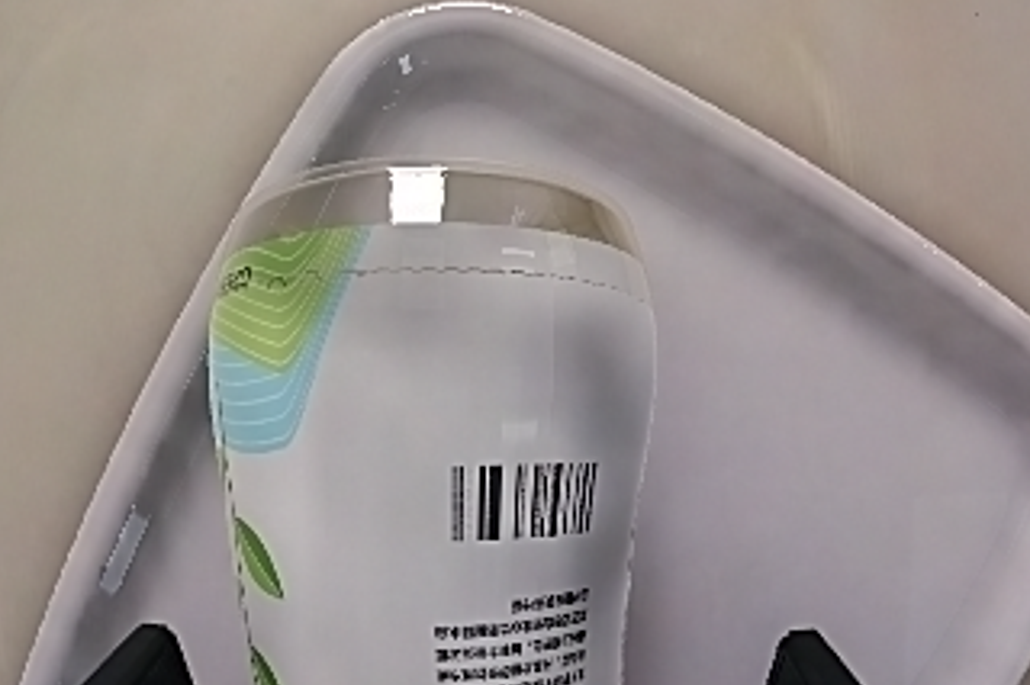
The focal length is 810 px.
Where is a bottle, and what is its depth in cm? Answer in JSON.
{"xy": [410, 477], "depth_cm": 9.4}
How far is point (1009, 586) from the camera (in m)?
0.159
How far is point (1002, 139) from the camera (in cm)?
16.4
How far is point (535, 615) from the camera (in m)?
0.100
